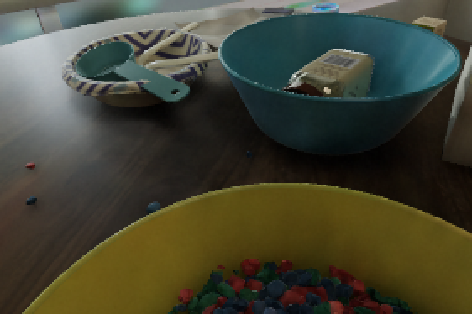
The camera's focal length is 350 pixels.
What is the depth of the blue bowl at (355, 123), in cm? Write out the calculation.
Physical size ≈ 13.3 cm
Edge pixels: (233, 84), (446, 84)
Apparent size = 446 - 233 = 213 px
Depth = focal length · physical size / apparent size = 350 · 13.3 / 213 = 21.9 cm
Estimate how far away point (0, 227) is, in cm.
22.6
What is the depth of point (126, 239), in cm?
12.9
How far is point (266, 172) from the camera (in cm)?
25.7
